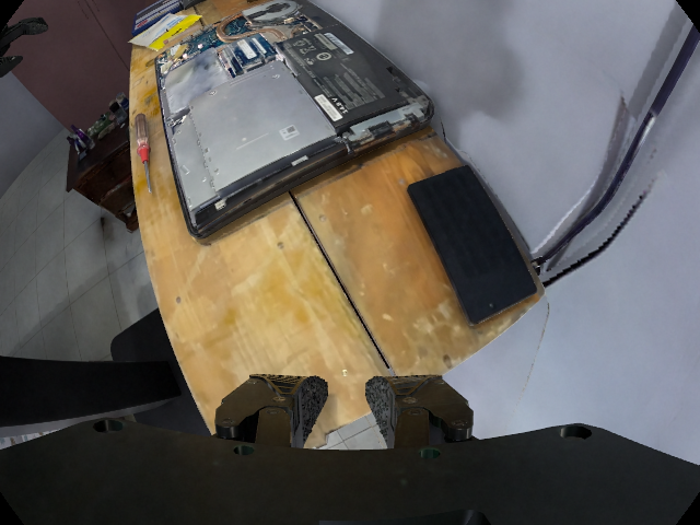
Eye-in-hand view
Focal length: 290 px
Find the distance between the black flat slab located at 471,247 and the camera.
Approximately 0.194 m.
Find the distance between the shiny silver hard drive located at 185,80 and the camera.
Approximately 0.241 m.
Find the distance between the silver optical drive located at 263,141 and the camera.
Approximately 0.205 m.
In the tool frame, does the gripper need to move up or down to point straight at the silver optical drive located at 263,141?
Up.
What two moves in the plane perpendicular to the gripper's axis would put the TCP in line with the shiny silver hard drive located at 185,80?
0.182 m to the left, 0.282 m up.
